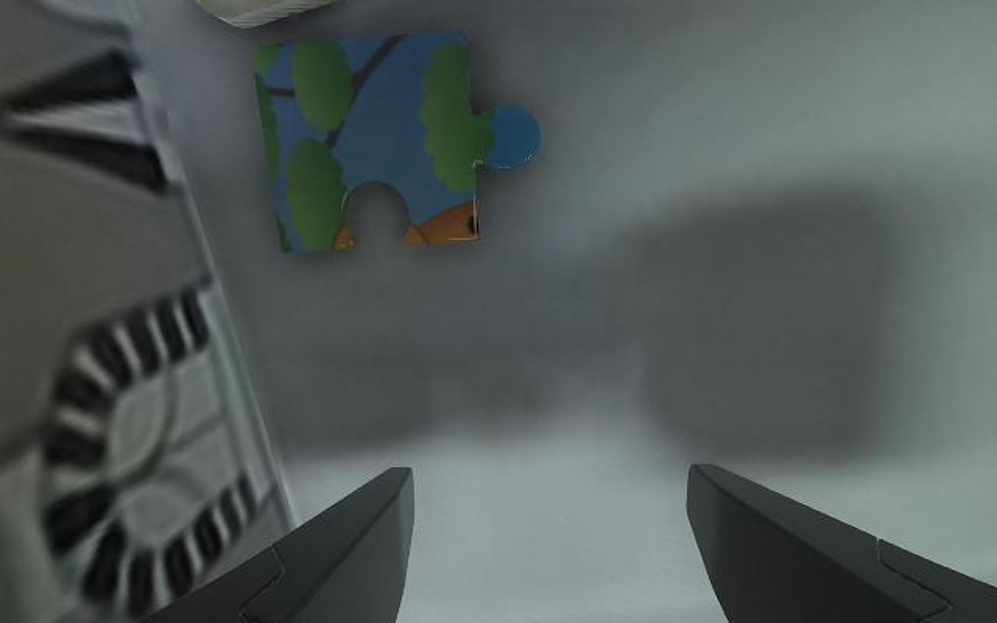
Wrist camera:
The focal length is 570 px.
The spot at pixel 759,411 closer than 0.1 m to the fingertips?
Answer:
yes
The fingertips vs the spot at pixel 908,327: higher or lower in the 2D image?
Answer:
lower
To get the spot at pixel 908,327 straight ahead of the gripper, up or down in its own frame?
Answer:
up
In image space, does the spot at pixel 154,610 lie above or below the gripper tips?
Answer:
below
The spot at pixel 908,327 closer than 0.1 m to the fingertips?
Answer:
yes
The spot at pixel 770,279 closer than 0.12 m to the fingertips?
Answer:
yes
